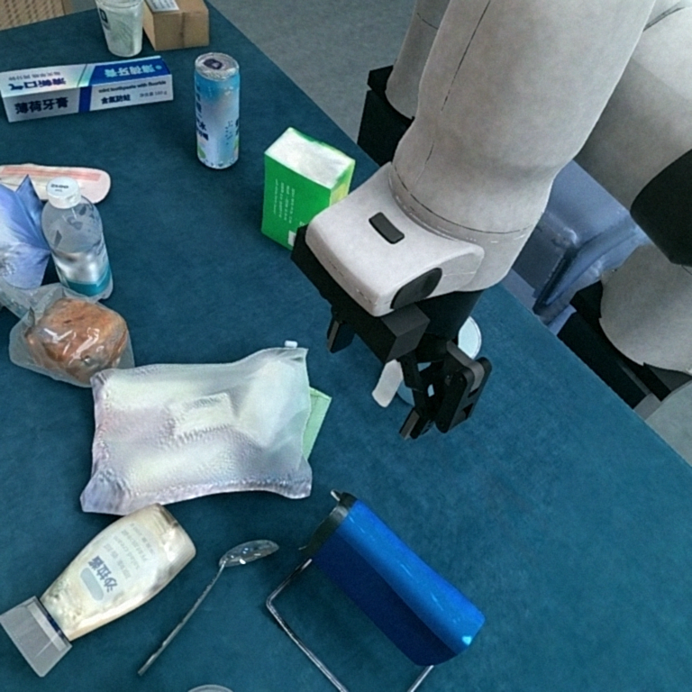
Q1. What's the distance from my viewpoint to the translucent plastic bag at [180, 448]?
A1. 25.4 inches

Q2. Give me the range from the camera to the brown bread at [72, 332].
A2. 26.8 inches

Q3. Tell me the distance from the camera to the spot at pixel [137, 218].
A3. 34.3 inches

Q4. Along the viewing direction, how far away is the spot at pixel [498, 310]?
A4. 34.4 inches

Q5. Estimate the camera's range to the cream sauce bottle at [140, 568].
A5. 23.1 inches

